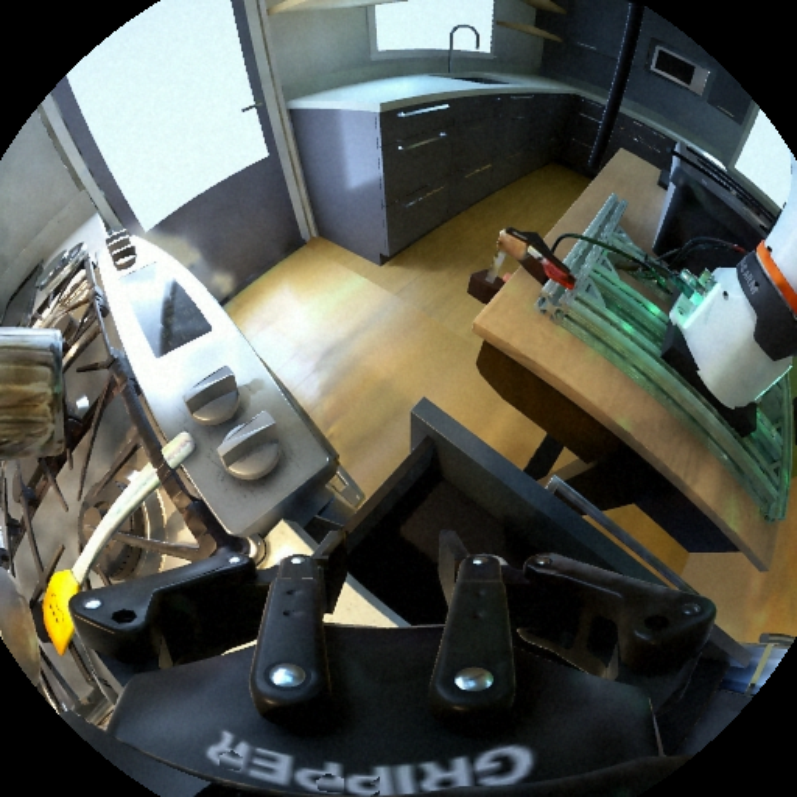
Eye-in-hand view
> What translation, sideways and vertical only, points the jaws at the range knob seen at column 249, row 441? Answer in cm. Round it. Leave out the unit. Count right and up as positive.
(-11, +4)
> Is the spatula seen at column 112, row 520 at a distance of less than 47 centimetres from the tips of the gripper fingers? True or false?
true
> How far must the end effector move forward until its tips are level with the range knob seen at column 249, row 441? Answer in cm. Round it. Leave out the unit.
9
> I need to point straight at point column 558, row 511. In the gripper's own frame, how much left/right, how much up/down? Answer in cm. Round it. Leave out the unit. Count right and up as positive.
(+16, -3)
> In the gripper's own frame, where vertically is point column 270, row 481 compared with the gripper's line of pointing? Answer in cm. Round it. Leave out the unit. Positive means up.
+1
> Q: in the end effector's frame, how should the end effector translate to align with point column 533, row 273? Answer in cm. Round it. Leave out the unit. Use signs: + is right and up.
(+18, +26)
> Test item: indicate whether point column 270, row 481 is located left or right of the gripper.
left
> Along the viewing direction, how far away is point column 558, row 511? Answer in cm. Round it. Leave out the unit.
28
